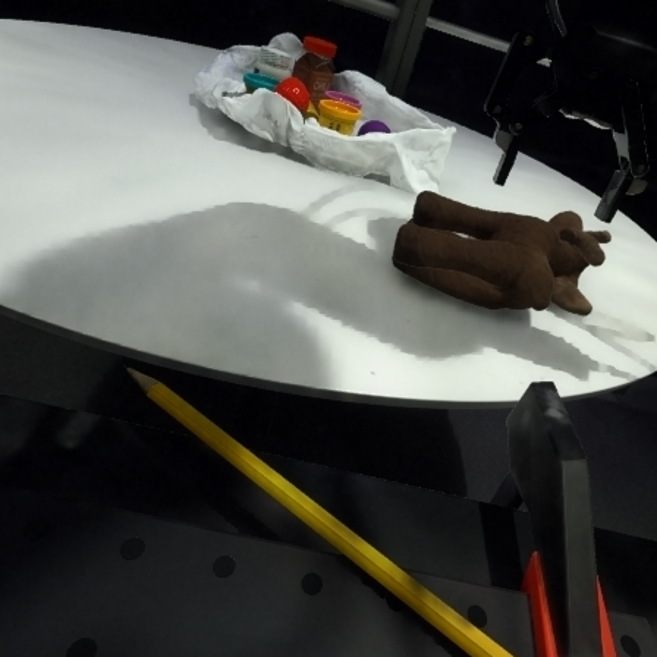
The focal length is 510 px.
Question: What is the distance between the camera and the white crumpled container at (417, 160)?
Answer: Roughly 56.2 centimetres

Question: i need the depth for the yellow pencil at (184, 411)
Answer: Roughly 18.8 centimetres

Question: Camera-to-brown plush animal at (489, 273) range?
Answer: Roughly 35.1 centimetres

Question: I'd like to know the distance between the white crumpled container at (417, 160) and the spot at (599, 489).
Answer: Roughly 112.7 centimetres

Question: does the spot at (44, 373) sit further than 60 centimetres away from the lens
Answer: Yep

